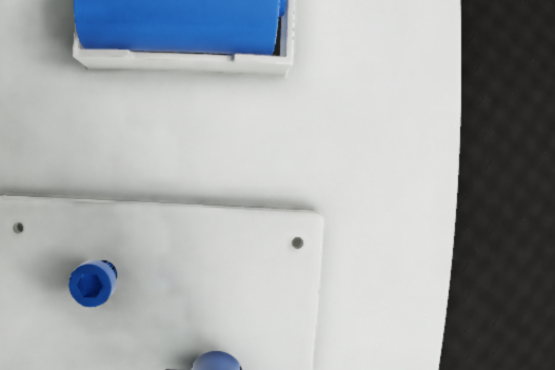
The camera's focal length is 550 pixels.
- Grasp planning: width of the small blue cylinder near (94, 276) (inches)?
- 0.5 inches
